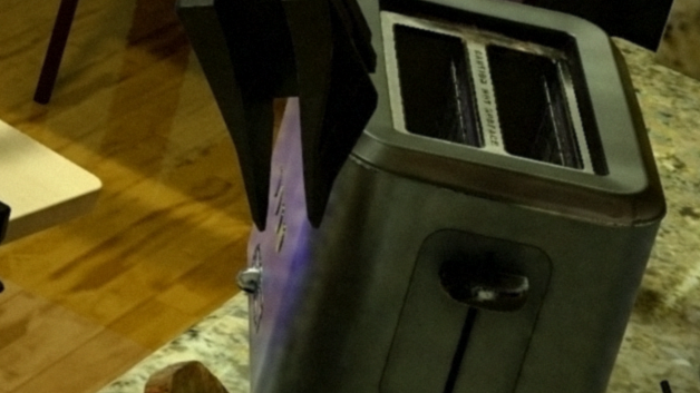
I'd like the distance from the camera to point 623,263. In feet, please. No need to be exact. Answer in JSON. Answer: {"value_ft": 5}
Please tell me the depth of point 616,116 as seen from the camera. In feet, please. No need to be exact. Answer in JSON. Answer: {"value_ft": 5}
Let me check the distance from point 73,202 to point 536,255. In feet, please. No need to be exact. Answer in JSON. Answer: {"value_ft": 2}
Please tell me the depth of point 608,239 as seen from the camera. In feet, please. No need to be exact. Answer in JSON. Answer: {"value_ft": 5}
